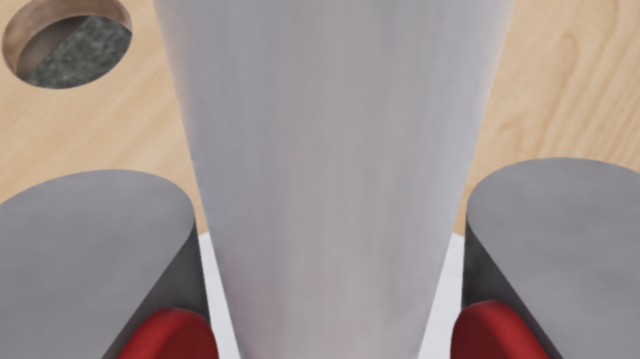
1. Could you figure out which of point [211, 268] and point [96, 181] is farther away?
Point [211, 268].
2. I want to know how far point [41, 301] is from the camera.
6.7cm.
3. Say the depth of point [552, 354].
6.0cm.
